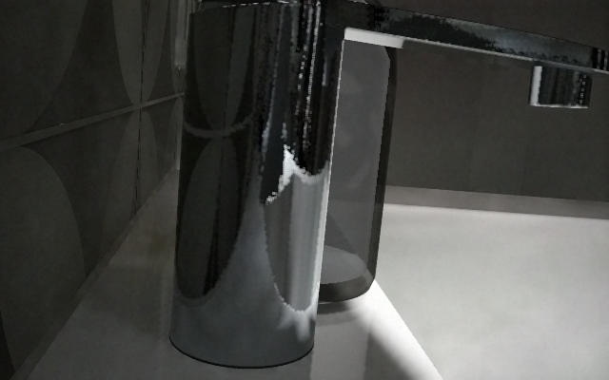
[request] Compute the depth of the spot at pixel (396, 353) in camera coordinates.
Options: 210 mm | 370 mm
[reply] 210 mm
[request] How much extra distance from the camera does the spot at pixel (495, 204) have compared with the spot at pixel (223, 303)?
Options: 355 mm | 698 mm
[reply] 355 mm
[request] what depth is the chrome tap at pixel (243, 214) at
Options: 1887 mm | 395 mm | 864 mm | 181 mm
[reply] 181 mm
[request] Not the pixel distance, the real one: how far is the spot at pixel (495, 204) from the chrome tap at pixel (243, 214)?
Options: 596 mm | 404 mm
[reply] 404 mm
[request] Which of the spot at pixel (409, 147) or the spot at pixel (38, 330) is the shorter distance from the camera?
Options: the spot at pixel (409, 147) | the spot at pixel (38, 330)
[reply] the spot at pixel (38, 330)
